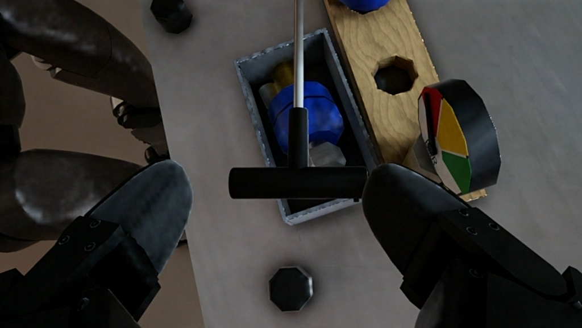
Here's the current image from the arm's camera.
| est. distance the dust cap at (x=181, y=14) to pixel (x=51, y=101) | 112cm |
| nearer to lens (the dust cap at (x=181, y=14) / the gauge at (x=446, y=119)) | The gauge |
| depth at pixel (x=51, y=101) | 120cm |
